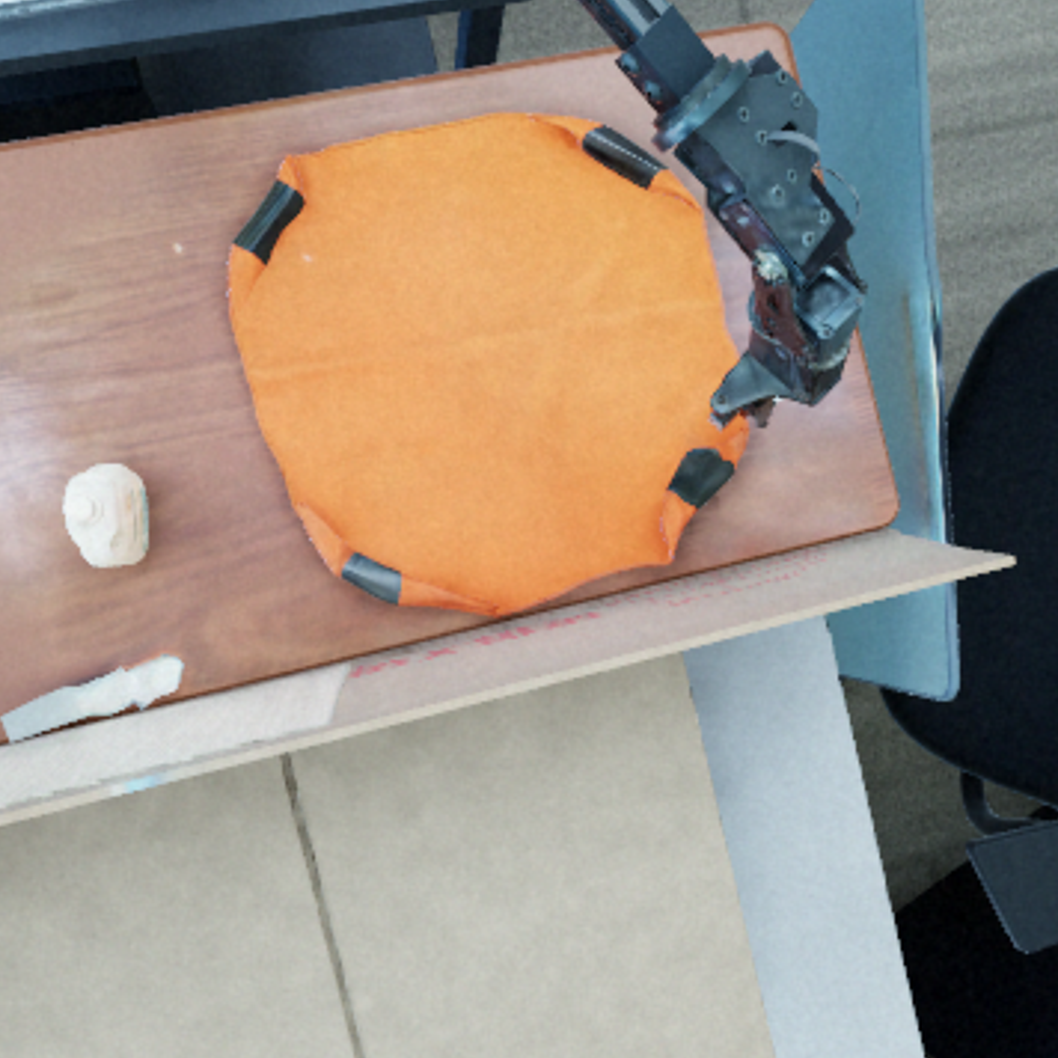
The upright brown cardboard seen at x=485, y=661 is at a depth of 60.9 centimeters.
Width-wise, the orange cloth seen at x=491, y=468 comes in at 30.5 centimeters.
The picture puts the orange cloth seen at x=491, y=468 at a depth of 69.6 centimeters.
